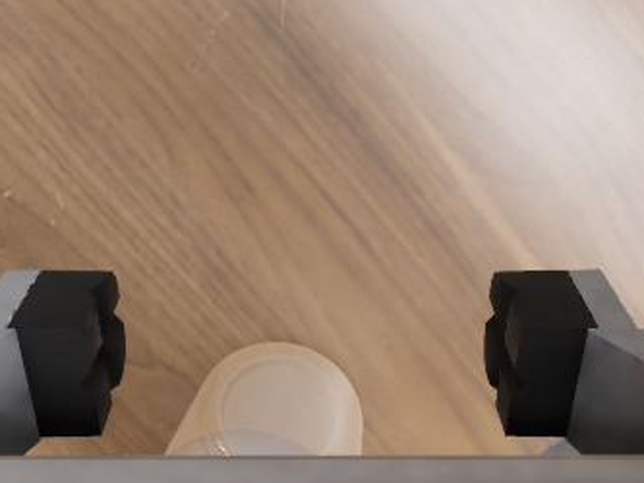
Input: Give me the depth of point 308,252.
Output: From the lens, point 308,252 is about 0.328 m away.
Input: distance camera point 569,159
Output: From where the picture was taken, point 569,159 is about 0.312 m away.
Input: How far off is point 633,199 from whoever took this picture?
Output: The distance between the camera and point 633,199 comes out to 0.313 m.
